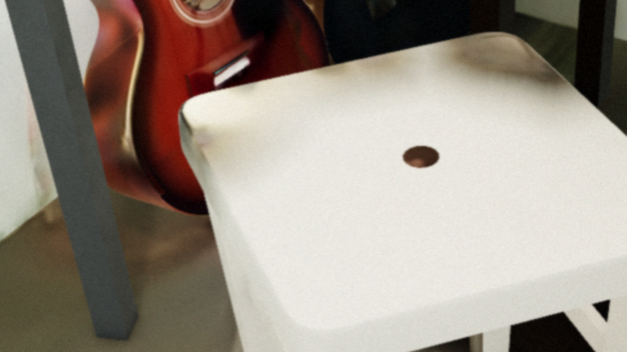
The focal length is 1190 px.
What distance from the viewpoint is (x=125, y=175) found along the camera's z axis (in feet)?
4.96

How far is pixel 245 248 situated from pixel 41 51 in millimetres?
394

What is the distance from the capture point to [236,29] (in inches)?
62.13

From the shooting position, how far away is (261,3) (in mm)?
1608

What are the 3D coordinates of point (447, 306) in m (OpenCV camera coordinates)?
(0.100, 0.097, 0.890)

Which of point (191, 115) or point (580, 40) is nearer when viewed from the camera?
point (191, 115)

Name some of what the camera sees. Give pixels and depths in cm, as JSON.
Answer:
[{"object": "white stool", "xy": [556, 177], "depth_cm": 98.8}]

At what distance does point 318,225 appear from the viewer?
3.163 feet

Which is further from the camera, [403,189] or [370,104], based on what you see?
[370,104]

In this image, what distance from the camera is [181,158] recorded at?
60.41 inches

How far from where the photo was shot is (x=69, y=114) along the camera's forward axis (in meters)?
1.27

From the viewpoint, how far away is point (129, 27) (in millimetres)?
1477

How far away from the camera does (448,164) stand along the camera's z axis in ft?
3.33

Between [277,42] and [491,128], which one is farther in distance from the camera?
[277,42]

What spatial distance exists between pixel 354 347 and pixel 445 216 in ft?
0.47

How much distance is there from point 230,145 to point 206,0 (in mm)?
593

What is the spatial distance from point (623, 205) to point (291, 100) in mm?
323

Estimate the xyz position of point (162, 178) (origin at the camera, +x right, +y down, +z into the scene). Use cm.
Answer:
(-19.1, 0.3, 151.0)
